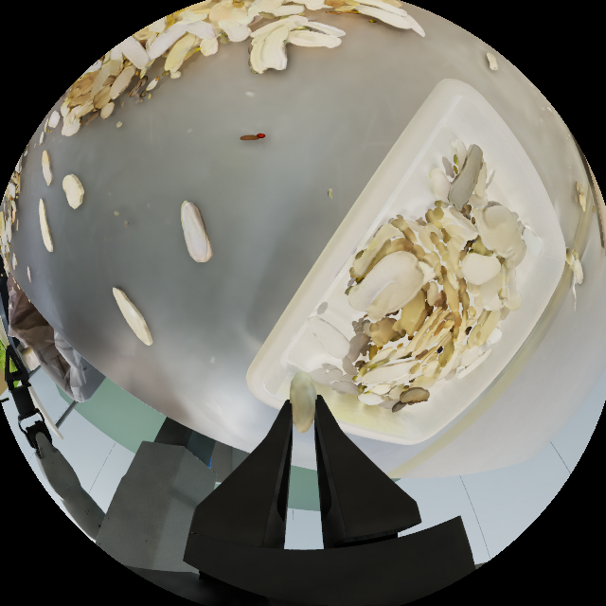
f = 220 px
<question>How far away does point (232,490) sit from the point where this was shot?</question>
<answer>42 millimetres.</answer>
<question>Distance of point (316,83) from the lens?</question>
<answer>89 millimetres.</answer>
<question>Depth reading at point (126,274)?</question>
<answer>139 millimetres.</answer>
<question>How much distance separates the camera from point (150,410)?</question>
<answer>1356 millimetres.</answer>
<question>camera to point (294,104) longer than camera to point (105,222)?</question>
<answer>No.</answer>
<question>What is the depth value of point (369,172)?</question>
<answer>115 millimetres.</answer>
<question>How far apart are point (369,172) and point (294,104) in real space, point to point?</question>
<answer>65 millimetres.</answer>
